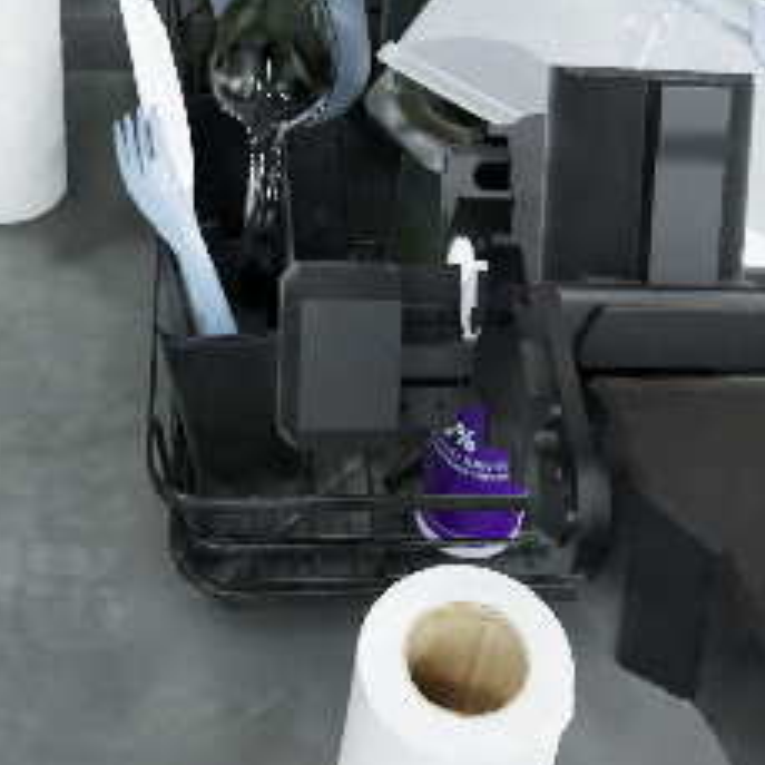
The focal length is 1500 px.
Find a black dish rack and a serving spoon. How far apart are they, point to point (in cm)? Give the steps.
Black dish rack: pixel (345, 506), depth ≈ 58.4 cm
Serving spoon: pixel (268, 65), depth ≈ 67.5 cm
Gap across the image ≈ 18.5 cm
Depth gap = 67.5 − 58.4 = 9.1 cm
Total distance = √(gap across the image² + depth gap²) = √(18.5² + 9.1²) = 20.6 cm
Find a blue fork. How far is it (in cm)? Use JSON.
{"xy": [168, 195], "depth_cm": 64.6}
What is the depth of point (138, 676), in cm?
65.0
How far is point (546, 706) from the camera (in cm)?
44.1
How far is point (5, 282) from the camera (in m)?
0.804
